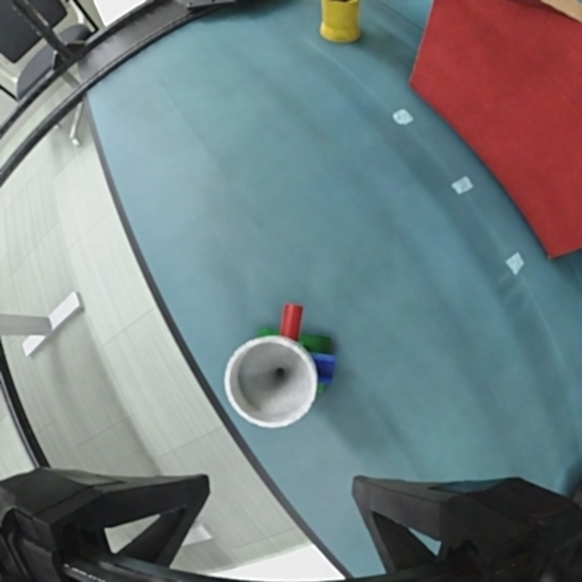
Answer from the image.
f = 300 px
Give me the depth of the toy at (256, 375). (Unit: millimetres) Reply in plain English.
The range from the camera to the toy at (256, 375) is 170 mm.
Give me the depth of the spot at (174, 553). (Unit: millimetres) Reply in plain English.
The range from the camera to the spot at (174, 553) is 73 mm.
Give me the depth of the spot at (425, 530). (Unit: millimetres) Reply in plain English.
The range from the camera to the spot at (425, 530) is 53 mm.
Give me the depth of the pin at (289, 318). (Unit: millimetres) Reply in plain English.
The range from the camera to the pin at (289, 318) is 206 mm.
Give me the depth of the yellow hollow cylinder at (345, 24). (Unit: millimetres) Reply in plain English.
The range from the camera to the yellow hollow cylinder at (345, 24) is 254 mm.
Give me the depth of the spot at (58, 345). (Unit: millimetres) Reply in plain English.
The range from the camera to the spot at (58, 345) is 1078 mm.
the camera and the spot at (14, 349) more than 2000 mm apart? Yes or no?
no
